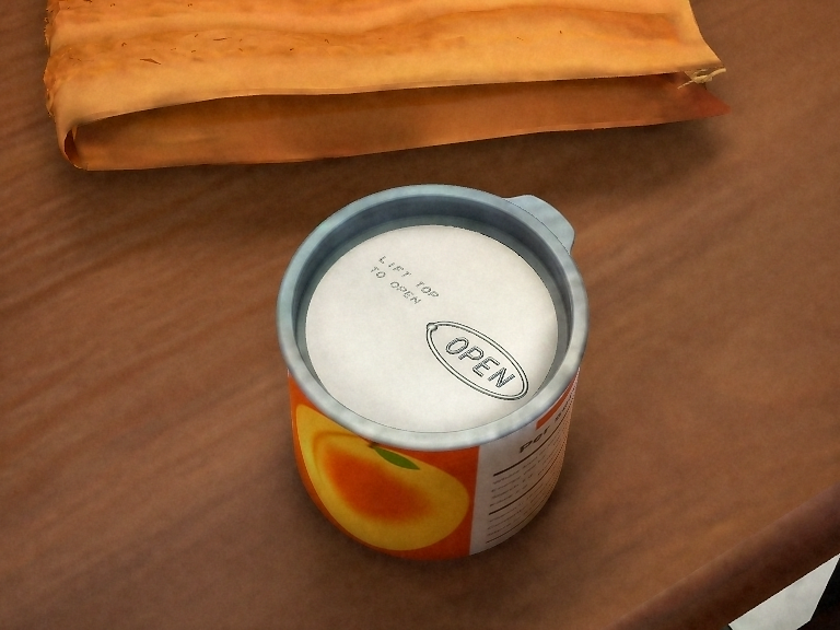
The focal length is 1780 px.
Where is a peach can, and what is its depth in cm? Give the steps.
Pixel: (422, 350)
Edge pixels: (275, 318), (589, 318)
Size in the image = 589 - 275 = 314 px
Actual size ≈ 6.6 cm
Depth = focal length * actual size / size in the image = 1780 * 6.6 / 314 = 37.4 cm
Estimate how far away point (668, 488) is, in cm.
41.6
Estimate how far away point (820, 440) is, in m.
0.42
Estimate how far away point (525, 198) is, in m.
0.39
